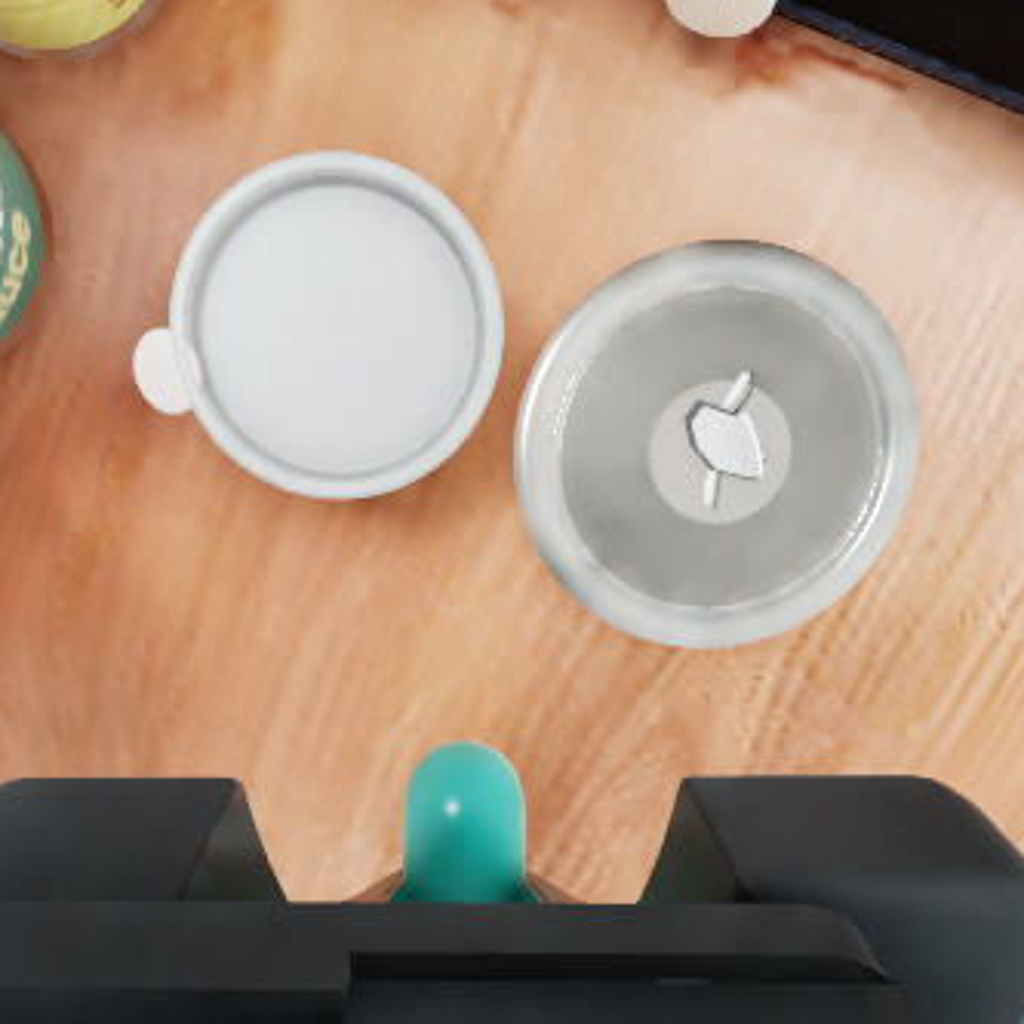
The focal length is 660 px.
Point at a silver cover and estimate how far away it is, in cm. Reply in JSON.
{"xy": [785, 438], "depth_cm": 16.5}
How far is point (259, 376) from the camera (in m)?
0.137
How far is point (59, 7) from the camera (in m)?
0.140
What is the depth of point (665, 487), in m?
0.167
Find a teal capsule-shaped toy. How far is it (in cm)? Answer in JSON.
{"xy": [456, 819], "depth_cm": 12.4}
